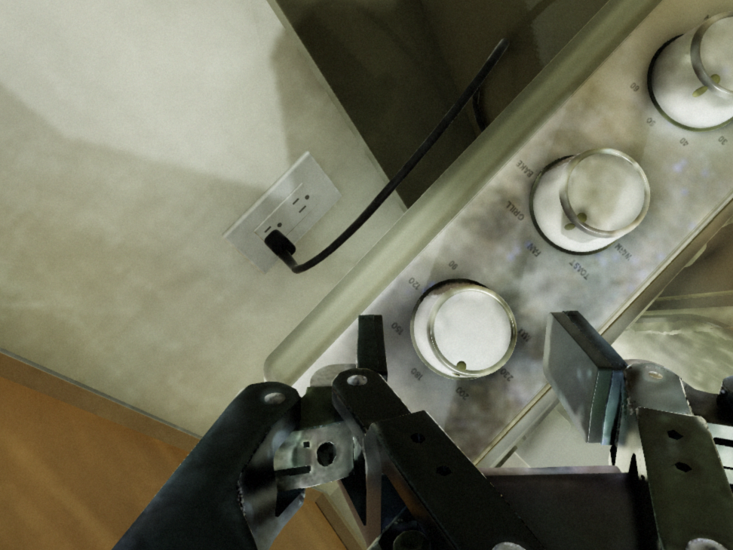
From where the camera is, is the spot at column 220, row 504 the more distant one compared to the spot at column 272, row 302? Answer yes or no.
no
From where the camera is, is the spot at column 384, row 228 the more distant one compared to the spot at column 183, row 29? Answer yes or no.
yes
From where the camera is, is the spot at column 509, row 498 the more distant one compared to the spot at column 99, row 211? Answer yes or no.
no
Not the pixel distance, the real one: how far is the spot at column 338, row 43 from the spot at column 183, row 29?
0.12 meters
How far away does the spot at column 338, row 43 sit from the point where this was shot?
0.43 meters
